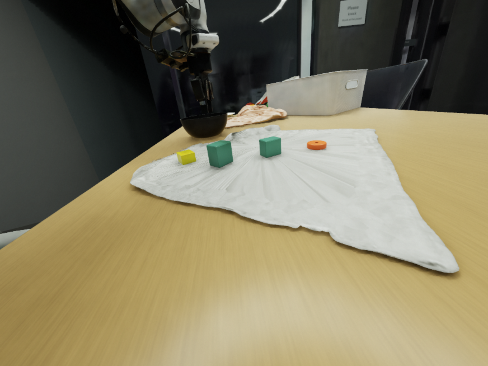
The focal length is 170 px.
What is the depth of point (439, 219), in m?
0.148
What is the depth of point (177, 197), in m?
0.232
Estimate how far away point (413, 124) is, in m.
0.439
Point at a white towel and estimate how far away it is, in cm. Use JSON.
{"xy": [348, 168], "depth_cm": 25.2}
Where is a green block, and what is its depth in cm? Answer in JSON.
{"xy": [221, 158], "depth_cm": 31.1}
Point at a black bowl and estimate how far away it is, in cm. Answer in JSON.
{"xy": [189, 123], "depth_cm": 55.5}
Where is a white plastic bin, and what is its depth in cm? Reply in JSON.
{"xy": [305, 90], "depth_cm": 75.4}
